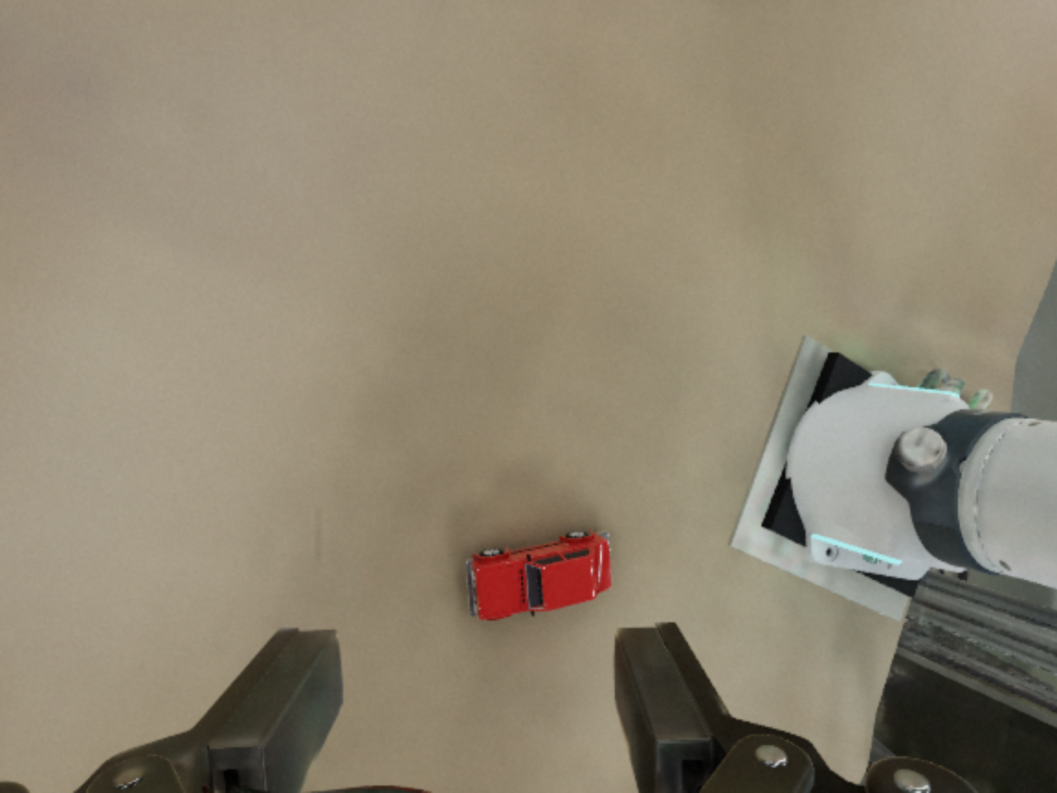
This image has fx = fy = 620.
Operator: I'd like the distance from the camera to the red toy car. (in cm) Just the number.
Robot: 43.8
Operator: So how long's the red toy car? (in cm) Just the number.
Robot: 11.0
Operator: Does the red toy car surpass 3 cm in width?
Robot: yes
